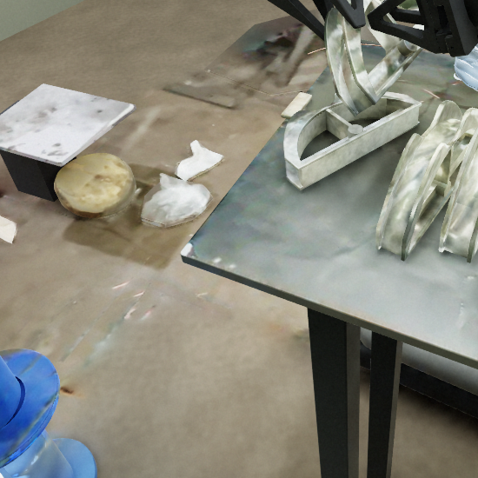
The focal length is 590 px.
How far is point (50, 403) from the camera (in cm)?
103.6
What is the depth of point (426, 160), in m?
0.52
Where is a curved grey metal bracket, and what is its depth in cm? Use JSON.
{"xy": [420, 199], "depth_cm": 49.9}
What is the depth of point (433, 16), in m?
0.48
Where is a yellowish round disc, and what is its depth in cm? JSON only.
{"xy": [96, 177], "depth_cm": 189.4}
